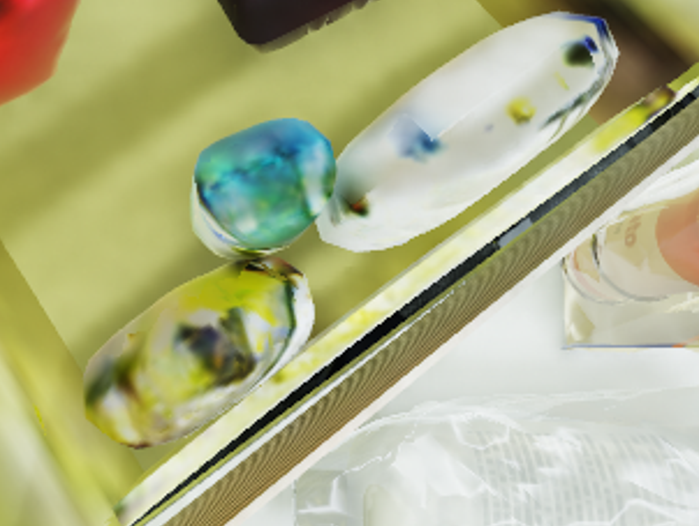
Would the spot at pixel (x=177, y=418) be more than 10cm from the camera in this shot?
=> yes
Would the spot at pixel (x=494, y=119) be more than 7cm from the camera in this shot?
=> yes
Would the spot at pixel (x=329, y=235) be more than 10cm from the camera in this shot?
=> yes
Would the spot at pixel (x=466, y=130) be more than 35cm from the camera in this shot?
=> no
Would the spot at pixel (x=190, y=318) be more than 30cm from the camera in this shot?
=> no
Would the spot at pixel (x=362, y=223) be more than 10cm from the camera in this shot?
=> yes
